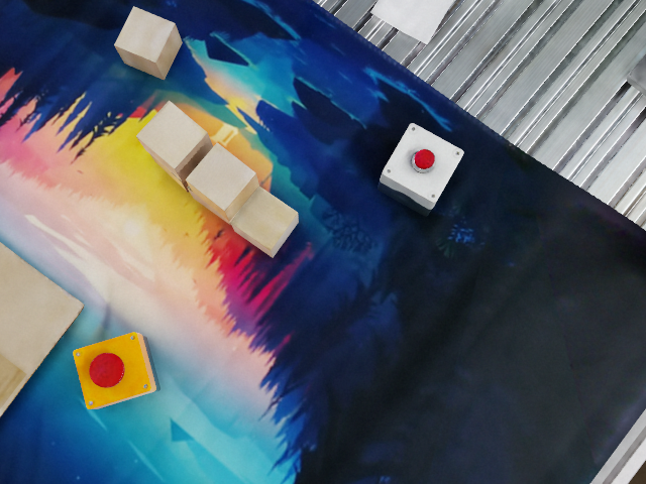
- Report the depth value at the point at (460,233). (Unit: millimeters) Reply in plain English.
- Maybe 1078 mm.
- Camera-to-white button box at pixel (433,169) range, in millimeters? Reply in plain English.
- About 1008 mm from the camera.
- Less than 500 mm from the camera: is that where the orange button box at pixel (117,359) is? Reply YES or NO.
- NO.
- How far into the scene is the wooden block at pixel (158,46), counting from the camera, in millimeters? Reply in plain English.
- 1055 mm from the camera.
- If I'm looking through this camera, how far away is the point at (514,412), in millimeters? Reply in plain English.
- Maybe 1040 mm.
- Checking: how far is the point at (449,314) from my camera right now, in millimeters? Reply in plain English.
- Around 1060 mm.
